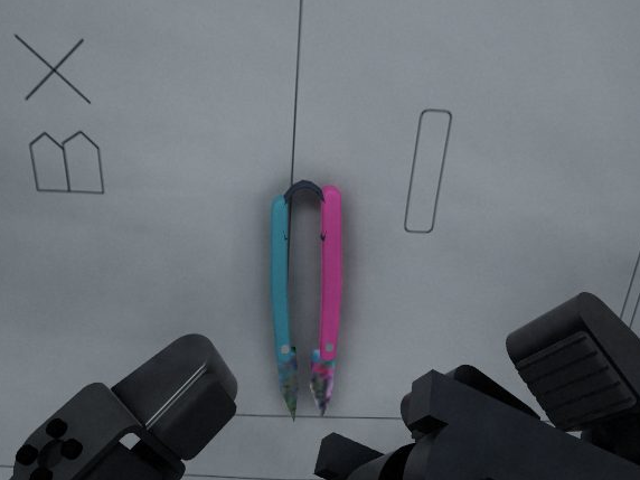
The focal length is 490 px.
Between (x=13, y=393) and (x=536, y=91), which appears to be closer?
(x=536, y=91)

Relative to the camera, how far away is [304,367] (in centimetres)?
19.0

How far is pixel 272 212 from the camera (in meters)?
0.161

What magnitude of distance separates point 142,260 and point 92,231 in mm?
19

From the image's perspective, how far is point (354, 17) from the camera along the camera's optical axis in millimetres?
147

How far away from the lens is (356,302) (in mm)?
182

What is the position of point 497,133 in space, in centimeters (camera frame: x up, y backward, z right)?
(3.5, -16.4, 5.9)

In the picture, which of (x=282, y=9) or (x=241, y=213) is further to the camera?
(x=241, y=213)

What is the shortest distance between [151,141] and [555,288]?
0.154m

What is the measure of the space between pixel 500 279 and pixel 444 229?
0.030 meters

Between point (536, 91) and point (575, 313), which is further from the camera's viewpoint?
point (536, 91)

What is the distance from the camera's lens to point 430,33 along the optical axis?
5.92 inches

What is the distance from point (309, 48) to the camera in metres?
0.150

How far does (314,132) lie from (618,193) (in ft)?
0.360

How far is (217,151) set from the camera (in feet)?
0.525

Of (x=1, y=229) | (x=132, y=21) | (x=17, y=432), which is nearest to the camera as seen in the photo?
(x=132, y=21)

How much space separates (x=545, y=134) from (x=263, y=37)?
0.097m

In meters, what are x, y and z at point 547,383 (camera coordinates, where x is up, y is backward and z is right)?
(-0.034, -0.116, 0.054)

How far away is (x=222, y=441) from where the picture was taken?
198 millimetres

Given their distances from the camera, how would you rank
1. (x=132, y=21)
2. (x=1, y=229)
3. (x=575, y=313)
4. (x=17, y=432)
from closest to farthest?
(x=575, y=313) → (x=132, y=21) → (x=1, y=229) → (x=17, y=432)

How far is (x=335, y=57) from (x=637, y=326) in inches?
6.15

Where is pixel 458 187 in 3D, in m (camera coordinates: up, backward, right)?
(0.018, -0.170, 0.048)

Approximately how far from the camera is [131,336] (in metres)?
0.180
